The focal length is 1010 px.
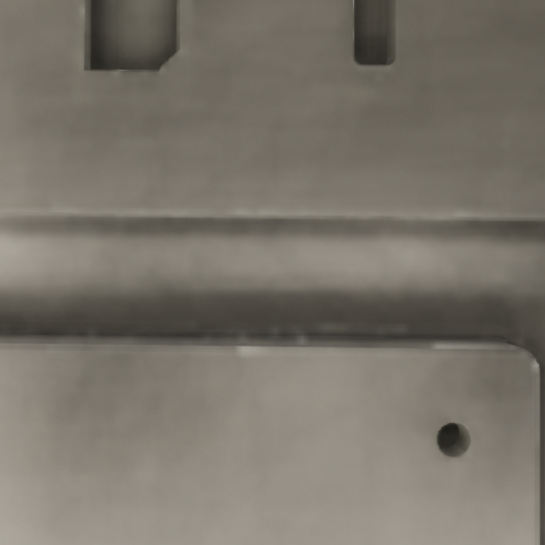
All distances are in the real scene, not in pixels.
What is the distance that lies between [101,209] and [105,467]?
2.9 cm

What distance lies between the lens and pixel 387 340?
12.3 cm

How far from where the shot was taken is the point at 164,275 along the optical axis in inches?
4.78

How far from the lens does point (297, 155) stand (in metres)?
0.12

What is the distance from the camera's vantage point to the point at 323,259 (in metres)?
0.12

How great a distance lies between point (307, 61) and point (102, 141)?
0.082 feet

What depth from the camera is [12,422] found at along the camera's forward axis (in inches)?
4.41

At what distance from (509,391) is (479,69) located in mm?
36

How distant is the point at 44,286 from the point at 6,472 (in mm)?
22

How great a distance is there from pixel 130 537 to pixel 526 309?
0.177ft

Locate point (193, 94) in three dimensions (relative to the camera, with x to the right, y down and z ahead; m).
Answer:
(-0.009, -0.020, 0.113)

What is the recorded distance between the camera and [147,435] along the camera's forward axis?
0.11 metres

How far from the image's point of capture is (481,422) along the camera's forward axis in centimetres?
11.9

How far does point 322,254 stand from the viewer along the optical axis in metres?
0.12

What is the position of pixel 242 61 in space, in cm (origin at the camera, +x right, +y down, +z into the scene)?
(-0.3, -2.4, 11.4)

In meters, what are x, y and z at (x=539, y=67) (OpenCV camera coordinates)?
(0.030, -0.023, 0.118)

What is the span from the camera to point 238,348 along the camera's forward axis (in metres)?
0.12
